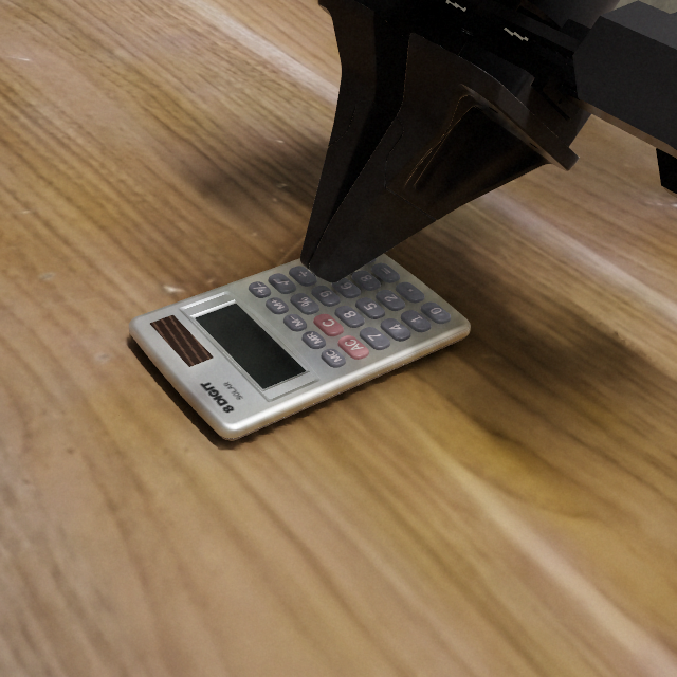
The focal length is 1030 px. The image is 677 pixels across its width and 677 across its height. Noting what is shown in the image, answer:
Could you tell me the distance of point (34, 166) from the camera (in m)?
0.377

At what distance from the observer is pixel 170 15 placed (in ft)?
1.627

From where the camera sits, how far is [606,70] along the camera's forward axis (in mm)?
228

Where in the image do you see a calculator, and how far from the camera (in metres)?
(219, 340), 0.294 metres

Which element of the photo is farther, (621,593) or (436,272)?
(436,272)

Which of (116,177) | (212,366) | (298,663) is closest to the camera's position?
(298,663)

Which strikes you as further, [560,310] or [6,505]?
[560,310]

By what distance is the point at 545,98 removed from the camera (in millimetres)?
271

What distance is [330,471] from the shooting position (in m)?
0.265

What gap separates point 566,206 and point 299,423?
15.3cm

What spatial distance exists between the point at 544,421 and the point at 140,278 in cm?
13.3

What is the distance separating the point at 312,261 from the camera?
0.298 metres

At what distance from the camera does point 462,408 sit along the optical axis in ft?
0.939

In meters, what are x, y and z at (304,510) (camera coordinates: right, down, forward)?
(-0.008, 0.042, 0.254)

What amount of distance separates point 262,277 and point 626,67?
133 mm

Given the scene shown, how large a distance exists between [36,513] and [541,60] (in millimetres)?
169

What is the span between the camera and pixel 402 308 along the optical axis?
30.9 centimetres

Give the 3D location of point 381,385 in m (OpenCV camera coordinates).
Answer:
(0.012, 0.013, 0.292)
